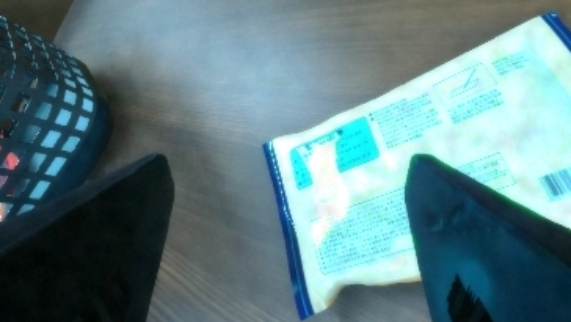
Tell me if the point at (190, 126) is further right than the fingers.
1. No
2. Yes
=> 1
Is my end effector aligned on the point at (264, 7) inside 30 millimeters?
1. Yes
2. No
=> 2
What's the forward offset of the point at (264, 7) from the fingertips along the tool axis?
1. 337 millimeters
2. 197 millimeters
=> 1
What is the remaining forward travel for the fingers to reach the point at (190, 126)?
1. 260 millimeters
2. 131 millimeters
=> 1
